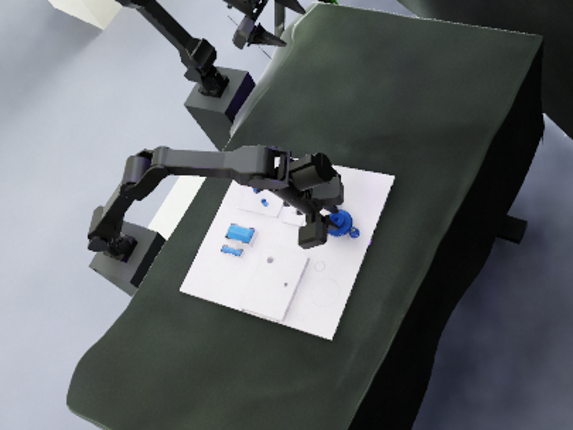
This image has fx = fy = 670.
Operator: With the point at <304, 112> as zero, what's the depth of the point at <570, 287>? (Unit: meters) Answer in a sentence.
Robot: The point at <570, 287> is farther from the camera than the point at <304, 112> by 0.32 m.
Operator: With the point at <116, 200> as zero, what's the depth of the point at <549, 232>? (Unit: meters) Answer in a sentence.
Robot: The point at <549, 232> is farther from the camera than the point at <116, 200> by 0.69 m.
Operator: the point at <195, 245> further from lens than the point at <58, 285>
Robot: No
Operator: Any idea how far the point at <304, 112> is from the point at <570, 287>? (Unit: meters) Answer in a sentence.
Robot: The Euclidean distance from the point at <304, 112> to the point at <570, 287> measures 0.97 m.
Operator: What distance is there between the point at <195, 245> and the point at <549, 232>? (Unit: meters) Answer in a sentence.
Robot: From the point at <195, 245> to the point at <549, 232> it is 1.14 m.
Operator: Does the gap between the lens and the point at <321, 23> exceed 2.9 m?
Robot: No
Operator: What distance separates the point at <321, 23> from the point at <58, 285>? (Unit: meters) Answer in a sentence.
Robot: The distance from the point at <321, 23> to the point at <58, 285> is 1.54 m.
